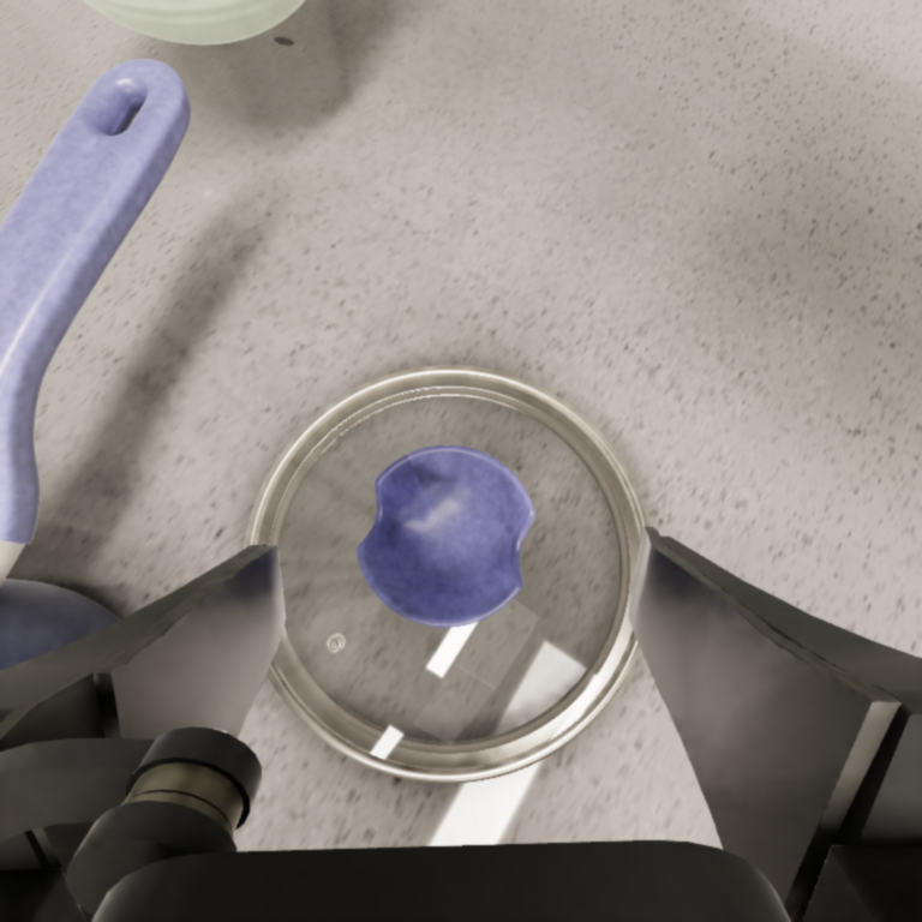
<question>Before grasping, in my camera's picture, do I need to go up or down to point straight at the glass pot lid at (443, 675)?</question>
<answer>Down</answer>
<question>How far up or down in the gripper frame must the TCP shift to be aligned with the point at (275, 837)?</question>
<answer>12.8 cm down</answer>
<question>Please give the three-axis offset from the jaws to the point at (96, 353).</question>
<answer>17.4 cm left / 2.8 cm up / 14.4 cm forward</answer>
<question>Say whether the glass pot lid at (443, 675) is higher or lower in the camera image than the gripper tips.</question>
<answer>Lower</answer>
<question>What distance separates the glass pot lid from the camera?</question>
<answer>18.3 cm</answer>
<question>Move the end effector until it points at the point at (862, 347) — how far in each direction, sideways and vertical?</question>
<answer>20.1 cm right / 3.0 cm up</answer>
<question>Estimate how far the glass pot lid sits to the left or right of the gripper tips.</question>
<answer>0.4 cm left</answer>
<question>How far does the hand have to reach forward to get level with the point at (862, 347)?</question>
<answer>14.4 cm</answer>
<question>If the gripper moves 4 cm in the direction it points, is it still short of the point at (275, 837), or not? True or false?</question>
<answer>False</answer>
